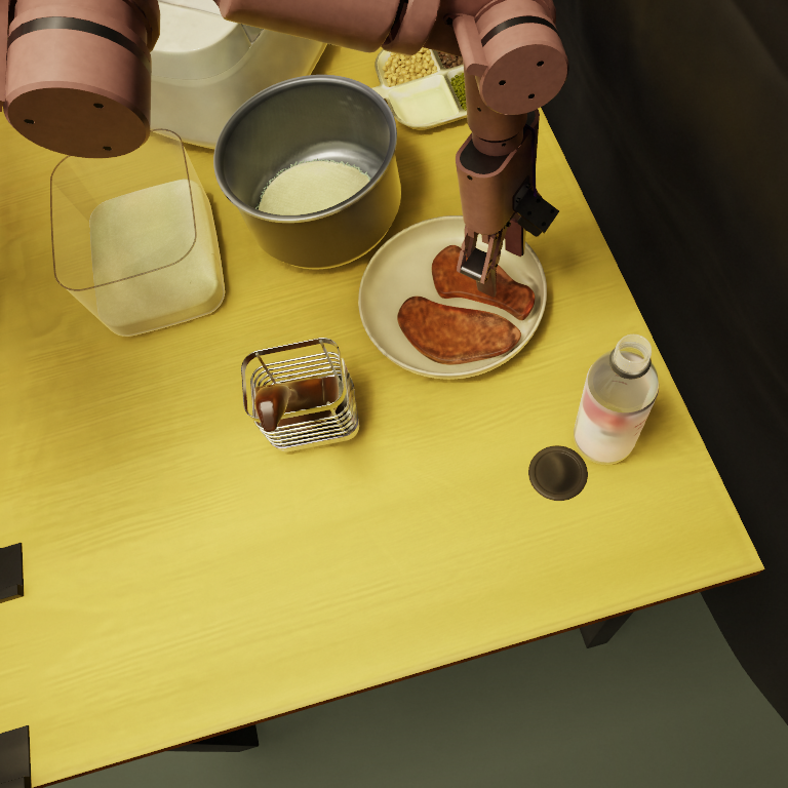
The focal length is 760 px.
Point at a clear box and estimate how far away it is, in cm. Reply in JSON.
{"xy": [75, 204], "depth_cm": 91.9}
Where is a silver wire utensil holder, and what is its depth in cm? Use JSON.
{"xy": [320, 435], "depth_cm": 78.2}
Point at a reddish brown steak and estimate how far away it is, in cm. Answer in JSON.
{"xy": [432, 320], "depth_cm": 83.9}
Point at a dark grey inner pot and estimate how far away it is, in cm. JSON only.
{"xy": [332, 233], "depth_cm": 83.3}
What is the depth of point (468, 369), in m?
0.815
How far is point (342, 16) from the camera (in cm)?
43.0
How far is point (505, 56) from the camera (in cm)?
45.2
